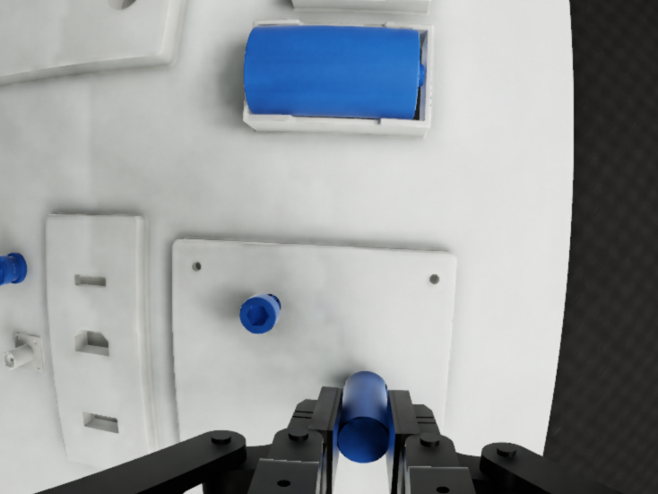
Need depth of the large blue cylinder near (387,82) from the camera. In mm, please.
I'd say 144mm.

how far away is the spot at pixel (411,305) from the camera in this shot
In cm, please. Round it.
I'd estimate 17cm.

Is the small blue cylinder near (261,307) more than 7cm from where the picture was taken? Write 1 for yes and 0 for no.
1

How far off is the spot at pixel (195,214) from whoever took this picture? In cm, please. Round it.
Roughly 18cm from the viewpoint.

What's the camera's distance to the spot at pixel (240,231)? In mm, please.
It's roughly 183mm from the lens.

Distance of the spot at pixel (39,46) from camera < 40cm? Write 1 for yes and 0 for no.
1

